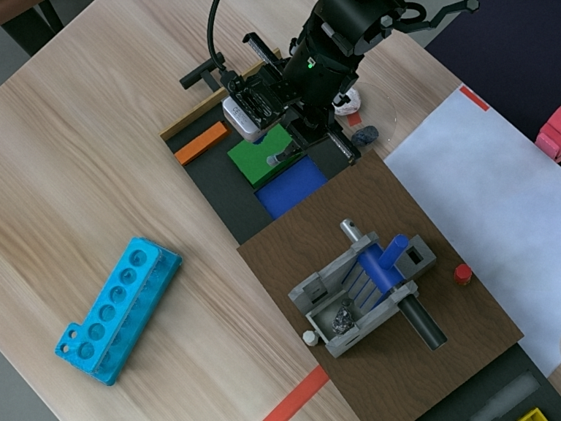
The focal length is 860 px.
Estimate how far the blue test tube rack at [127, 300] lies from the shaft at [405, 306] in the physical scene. 31.1 centimetres
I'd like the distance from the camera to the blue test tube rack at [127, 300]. 91.8 centimetres
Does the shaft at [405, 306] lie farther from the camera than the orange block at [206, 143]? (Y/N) N
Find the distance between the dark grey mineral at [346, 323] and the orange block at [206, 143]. 28.4 centimetres
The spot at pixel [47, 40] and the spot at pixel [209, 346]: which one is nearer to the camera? the spot at pixel [209, 346]
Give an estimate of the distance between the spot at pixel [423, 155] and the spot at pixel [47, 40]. 67.3 centimetres
